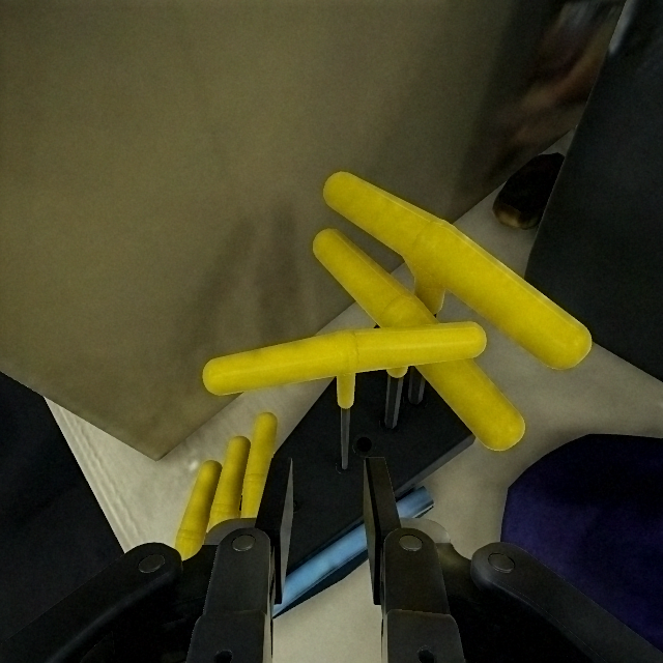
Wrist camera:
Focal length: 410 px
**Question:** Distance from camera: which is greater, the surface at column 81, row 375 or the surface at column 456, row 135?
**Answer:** The surface at column 456, row 135

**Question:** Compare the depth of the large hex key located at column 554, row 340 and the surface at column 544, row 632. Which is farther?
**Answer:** The large hex key located at column 554, row 340

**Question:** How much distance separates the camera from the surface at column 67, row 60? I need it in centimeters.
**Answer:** 14.0cm

